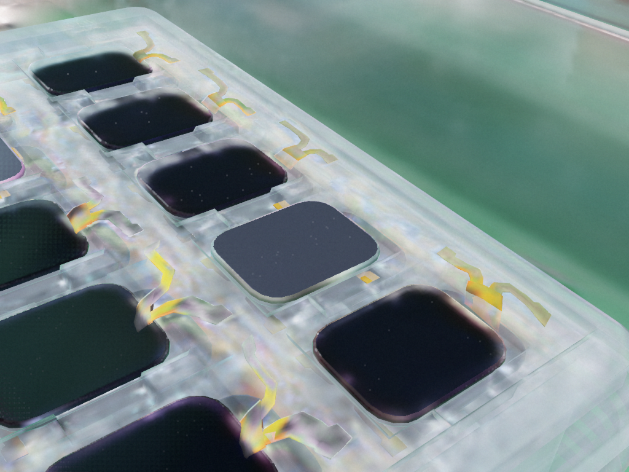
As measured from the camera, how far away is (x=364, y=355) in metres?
0.188

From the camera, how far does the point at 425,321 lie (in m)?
0.199

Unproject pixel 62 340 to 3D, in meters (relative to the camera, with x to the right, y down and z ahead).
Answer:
(-0.063, 0.026, 0.186)

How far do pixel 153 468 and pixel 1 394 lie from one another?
0.042m

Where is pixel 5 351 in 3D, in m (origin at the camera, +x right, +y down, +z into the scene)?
(-0.076, 0.028, 0.182)

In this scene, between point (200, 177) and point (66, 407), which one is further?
point (200, 177)

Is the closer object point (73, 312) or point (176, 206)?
point (73, 312)

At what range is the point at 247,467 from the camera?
0.160 meters

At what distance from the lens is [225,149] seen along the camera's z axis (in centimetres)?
26.4

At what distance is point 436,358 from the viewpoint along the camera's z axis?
0.619 feet

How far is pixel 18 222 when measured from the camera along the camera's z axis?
8.80 inches

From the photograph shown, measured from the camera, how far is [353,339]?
0.192 m

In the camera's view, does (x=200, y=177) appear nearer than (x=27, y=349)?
No

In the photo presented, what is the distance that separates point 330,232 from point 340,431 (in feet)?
0.252

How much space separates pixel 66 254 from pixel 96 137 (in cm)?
6.7

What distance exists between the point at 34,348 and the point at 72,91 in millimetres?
141

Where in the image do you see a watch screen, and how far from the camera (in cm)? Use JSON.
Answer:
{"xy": [102, 326], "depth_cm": 19.1}

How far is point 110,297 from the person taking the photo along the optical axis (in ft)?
0.656
